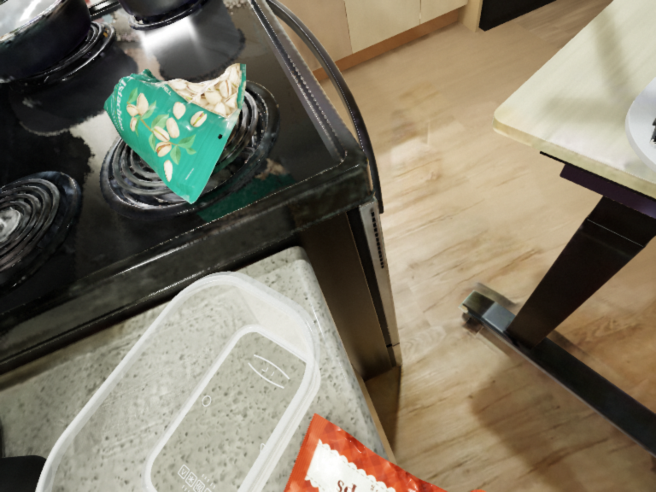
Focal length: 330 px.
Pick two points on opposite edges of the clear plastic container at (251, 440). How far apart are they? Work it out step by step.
Physical span ≈ 13.3 cm
Edges: (115, 368), (278, 461)
Span in the image = √((278 − 115)² + (461 − 368)²) = 188 px
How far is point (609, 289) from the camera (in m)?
1.072
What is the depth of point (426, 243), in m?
1.295
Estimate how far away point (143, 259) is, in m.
0.313
